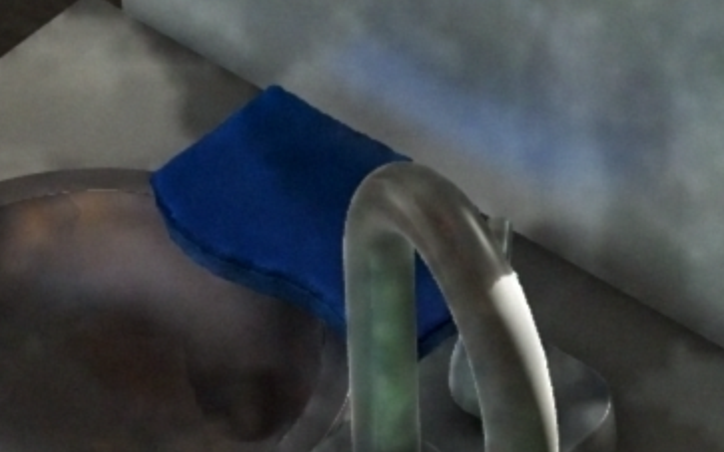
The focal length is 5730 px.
1. how far between pixel (495, 419) and pixel (517, 166)
Use m.
0.23 m
2. how far between pixel (541, 4) and pixel (421, 437)
Use m.
0.13 m
3. how far between pixel (0, 329) and pixel (429, 68)
Use m.
0.16 m
4. What is the distance between the camera and pixel (0, 329) in m?
1.76 m
